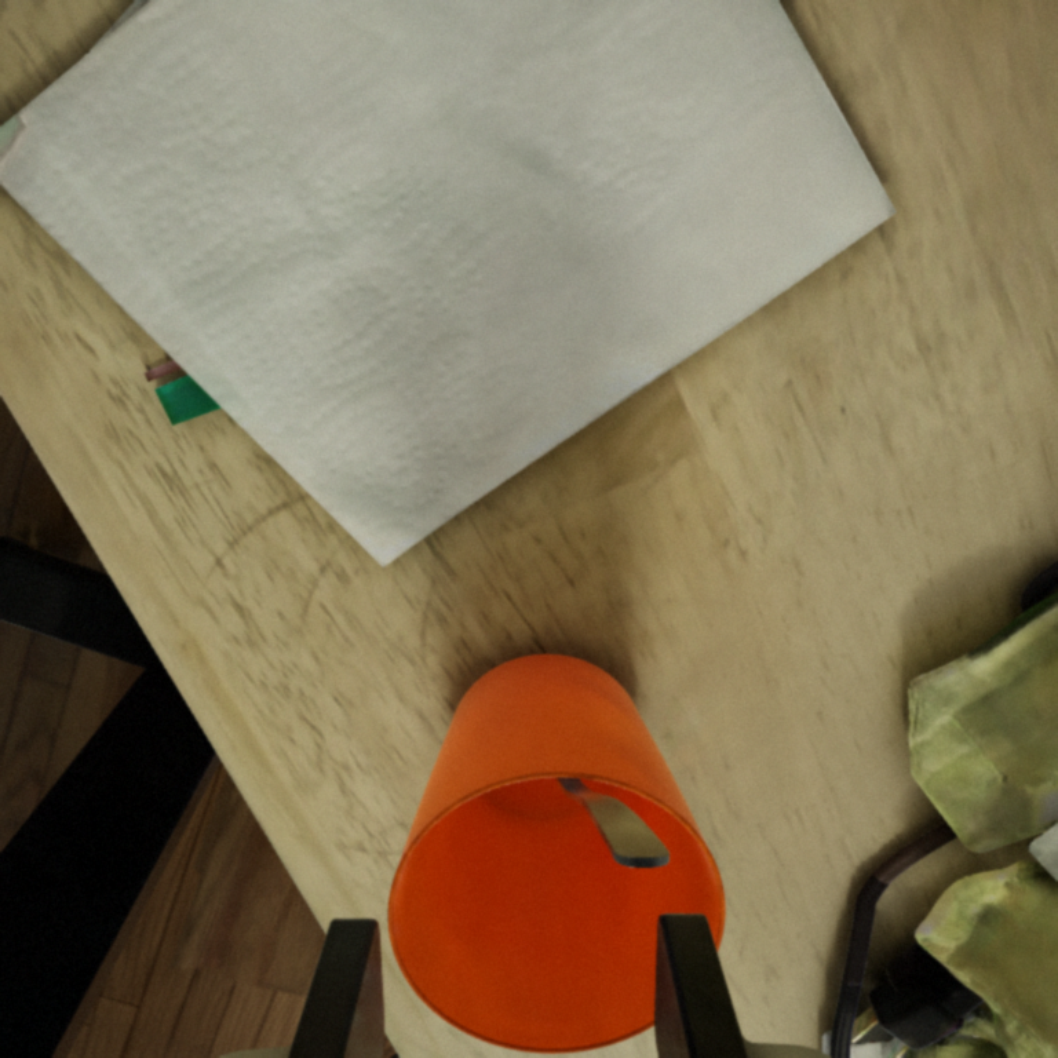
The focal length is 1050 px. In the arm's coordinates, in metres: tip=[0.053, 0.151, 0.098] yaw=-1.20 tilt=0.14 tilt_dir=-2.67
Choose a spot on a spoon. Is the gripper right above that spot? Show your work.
Spoon: pixel (624, 835)
Going straight down, the gripper lands at: (517, 595)
Gap right in the image ≈ 0.017 m
Gap up in the image ≈ 0.013 m (measured parallel to the ground, though from here the point appears below the landing spot)
Image right, in the arm's axes = (cos(yaw), sin(yaw)) = (cos(-1.20), sin(-1.20)) = (0.362, -0.932)
Image up, in the arm's axes = (-sin(yaw), cos(yaw)) = (0.932, 0.362)
Move = gap right · image right + gap up · image up = 0.017 · (0.362, -0.932) + 0.013 · (0.932, 0.362) = (0.018, -0.011) m
Target = tip + move = (0.053, 0.151) + (0.018, -0.011) = (0.071, 0.140) m
Distance to move = √(0.018² + (-0.011)²) = 0.021 m
Lined up (within 0.02 m)? 0.021 ≥ 0.02, so no
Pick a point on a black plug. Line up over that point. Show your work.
Black plug: pixel (915, 1000)
Going straight down, the gripper lands at: (517, 595)
Gap right in the image ≈ 0.124 m
Gap up in the image ≈ -0.129 m
Image right, in the arm's axes = (cos(yaw), sin(yaw)) = (cos(-1.20), sin(-1.20)) = (0.362, -0.932)
Image up, in the arm's axes = (-sin(yaw), cos(yaw)) = (0.932, 0.362)
Move = gap right · image right + gap up · image up = 0.124 · (0.362, -0.932) + (-0.129) · (0.932, 0.362) = (-0.075, -0.162) m
Target = tip + move = (0.053, 0.151) + (-0.075, -0.162) = (-0.022, -0.011) m
Distance to move = √((-0.075)² + (-0.162)²) = 0.179 m
Already lined up (within 0.02 m)? 0.179 ≥ 0.02, so no
